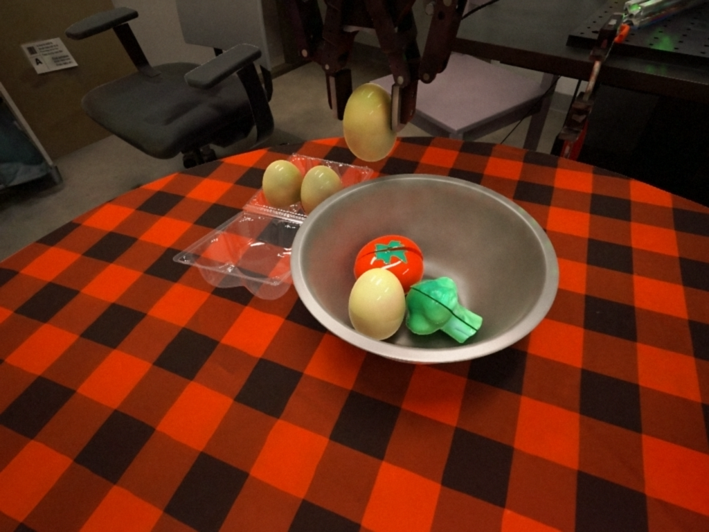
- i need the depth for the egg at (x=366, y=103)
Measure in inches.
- It's 12.5in away.
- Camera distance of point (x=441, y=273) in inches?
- 15.5in, roughly.
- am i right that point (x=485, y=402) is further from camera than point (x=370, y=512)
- yes
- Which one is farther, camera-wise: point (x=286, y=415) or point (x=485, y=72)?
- It would be point (x=485, y=72).
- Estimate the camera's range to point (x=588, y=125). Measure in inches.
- I'd say 44.4in.
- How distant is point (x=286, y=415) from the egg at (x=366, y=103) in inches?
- Straight line: 9.5in.
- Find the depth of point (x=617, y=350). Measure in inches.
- 13.1in or so.
